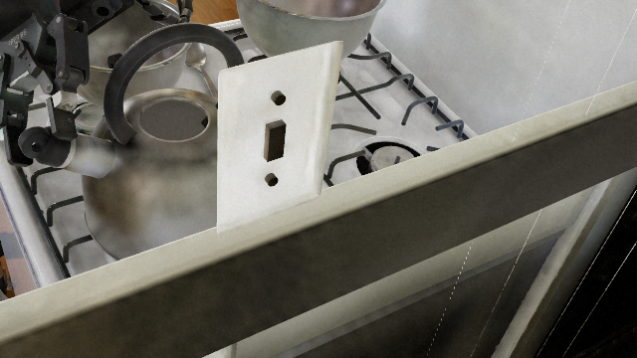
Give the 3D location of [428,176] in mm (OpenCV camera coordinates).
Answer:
(78, -2, 497)

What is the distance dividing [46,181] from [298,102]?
1.863 feet

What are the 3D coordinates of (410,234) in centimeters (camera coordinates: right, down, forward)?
(6.9, 4.1, 52.8)

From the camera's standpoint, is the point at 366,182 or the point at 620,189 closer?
the point at 366,182

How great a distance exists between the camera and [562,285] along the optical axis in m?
1.099

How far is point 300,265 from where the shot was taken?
47.3 cm

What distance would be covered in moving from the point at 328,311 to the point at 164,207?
190 millimetres

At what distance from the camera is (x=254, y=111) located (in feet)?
1.222

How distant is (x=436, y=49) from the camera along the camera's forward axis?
1.159 metres

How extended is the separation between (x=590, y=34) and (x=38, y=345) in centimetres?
75.6

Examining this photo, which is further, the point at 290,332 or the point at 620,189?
the point at 620,189

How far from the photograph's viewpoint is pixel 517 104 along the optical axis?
1.037 m

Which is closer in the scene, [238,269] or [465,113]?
[238,269]

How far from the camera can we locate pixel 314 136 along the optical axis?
1.355 feet

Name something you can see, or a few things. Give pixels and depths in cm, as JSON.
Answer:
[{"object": "black burner grate", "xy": [359, 92], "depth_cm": 99.4}]

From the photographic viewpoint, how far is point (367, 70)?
111.4 centimetres

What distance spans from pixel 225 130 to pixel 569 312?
3.058 ft

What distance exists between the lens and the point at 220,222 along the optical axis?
0.417m
